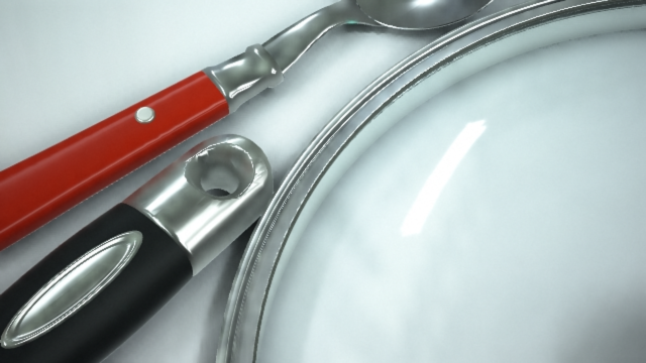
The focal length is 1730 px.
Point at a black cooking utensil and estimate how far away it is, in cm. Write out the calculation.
Position in the image: (95, 315)
Endpoints: (98, 216), (169, 301)
Size in the image = sqrt((169 - 98)**2 + (301 - 216)**2) = 111 px
Real size ~ 2.6 cm
Depth = focal length * real size / size in the image = 1730 * 2.6 / 111 = 40.5 cm
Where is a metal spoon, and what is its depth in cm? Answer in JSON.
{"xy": [242, 78], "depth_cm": 44.0}
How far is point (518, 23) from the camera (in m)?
0.446
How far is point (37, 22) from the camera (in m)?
0.460
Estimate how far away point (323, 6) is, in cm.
46.5
